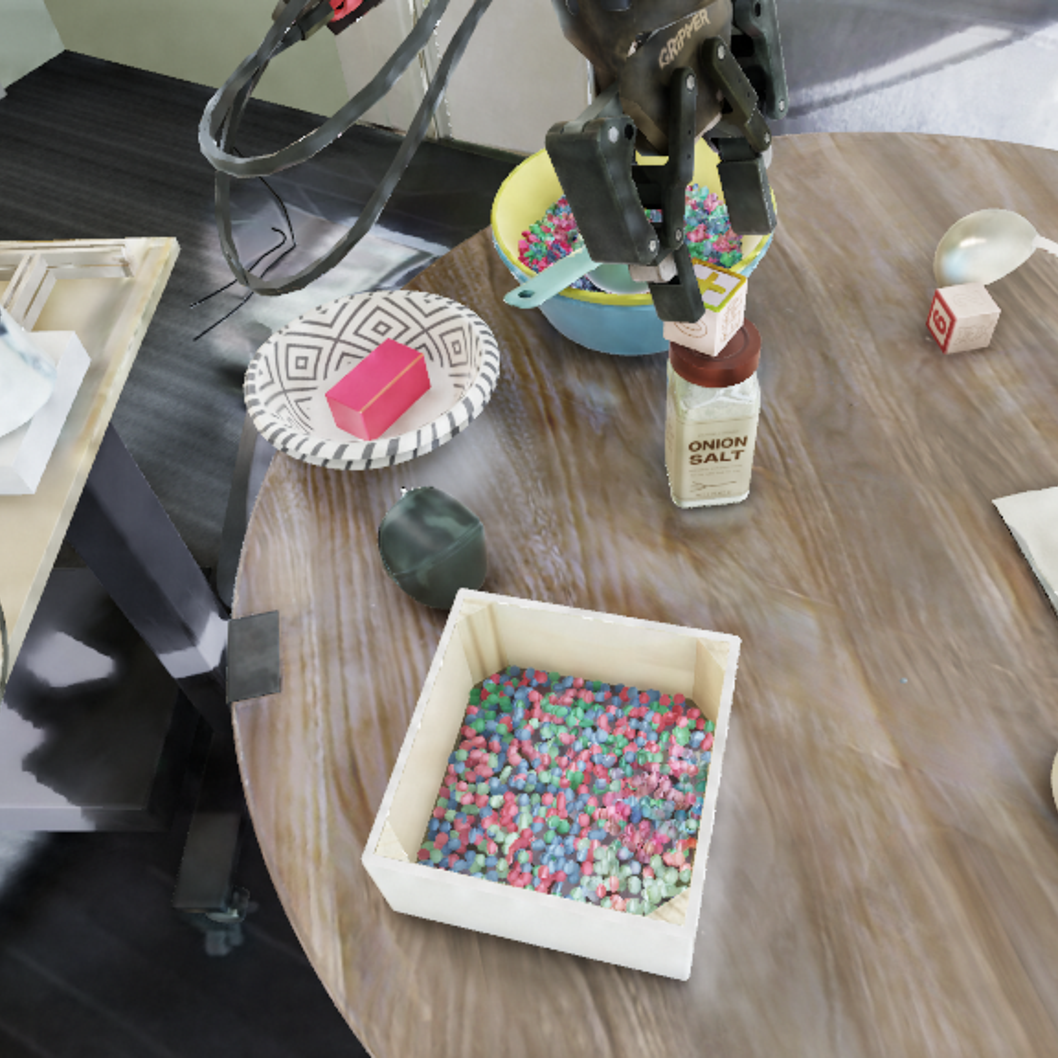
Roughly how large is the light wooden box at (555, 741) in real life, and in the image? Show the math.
Real size ≈ 14.2 cm
Edge pixels: (521, 940), (578, 608)
Size in the image = √((578 − 521)² + (940 − 608)²) = 337 px
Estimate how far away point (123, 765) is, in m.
1.393
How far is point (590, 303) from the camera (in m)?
0.573
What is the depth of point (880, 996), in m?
0.404
